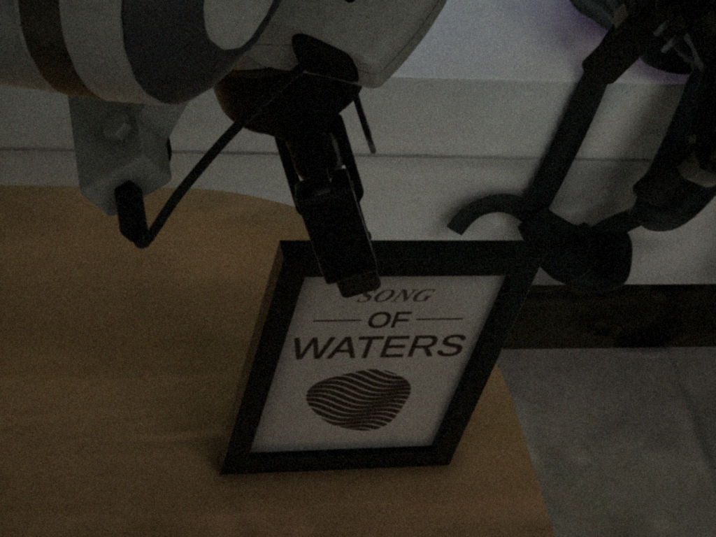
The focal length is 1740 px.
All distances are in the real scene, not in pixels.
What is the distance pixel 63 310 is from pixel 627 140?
2.120 feet

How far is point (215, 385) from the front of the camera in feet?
3.678

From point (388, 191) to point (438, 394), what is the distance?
1.738 ft

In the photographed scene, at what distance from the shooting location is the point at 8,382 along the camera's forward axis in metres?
1.085

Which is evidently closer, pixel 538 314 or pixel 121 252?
pixel 121 252

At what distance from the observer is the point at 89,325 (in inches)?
44.51

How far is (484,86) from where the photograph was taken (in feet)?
4.905

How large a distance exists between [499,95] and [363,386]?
0.526 m

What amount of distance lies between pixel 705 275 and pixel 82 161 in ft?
3.678

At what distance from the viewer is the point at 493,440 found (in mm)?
1144

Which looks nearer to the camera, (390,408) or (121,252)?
(390,408)

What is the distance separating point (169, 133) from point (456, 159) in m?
0.793

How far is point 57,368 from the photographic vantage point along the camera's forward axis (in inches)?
43.35

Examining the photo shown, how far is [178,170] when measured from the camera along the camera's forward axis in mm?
1497

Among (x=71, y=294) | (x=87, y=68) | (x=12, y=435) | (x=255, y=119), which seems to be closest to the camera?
(x=87, y=68)

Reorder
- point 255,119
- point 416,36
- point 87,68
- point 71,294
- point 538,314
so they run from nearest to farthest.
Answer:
point 87,68 → point 416,36 → point 255,119 → point 71,294 → point 538,314

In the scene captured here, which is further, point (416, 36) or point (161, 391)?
point (161, 391)

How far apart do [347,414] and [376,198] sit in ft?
1.773

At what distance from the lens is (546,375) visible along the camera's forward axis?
179.4 cm

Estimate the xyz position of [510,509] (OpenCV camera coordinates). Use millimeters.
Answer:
(97, 153, 1109)

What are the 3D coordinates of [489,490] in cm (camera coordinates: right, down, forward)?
(8.4, 14.2, 111.6)

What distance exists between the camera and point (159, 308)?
115.4 centimetres

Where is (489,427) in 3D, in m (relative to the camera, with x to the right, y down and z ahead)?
(0.087, 0.105, 1.151)
